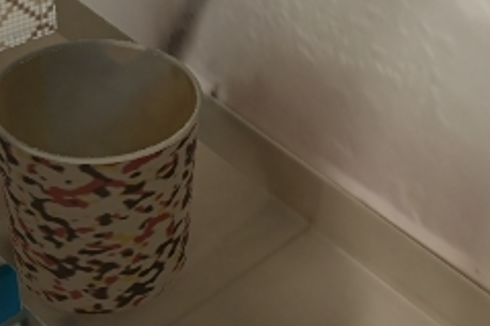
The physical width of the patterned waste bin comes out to eight inches.
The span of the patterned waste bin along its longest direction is thirteen inches.
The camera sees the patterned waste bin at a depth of thirty-two inches.
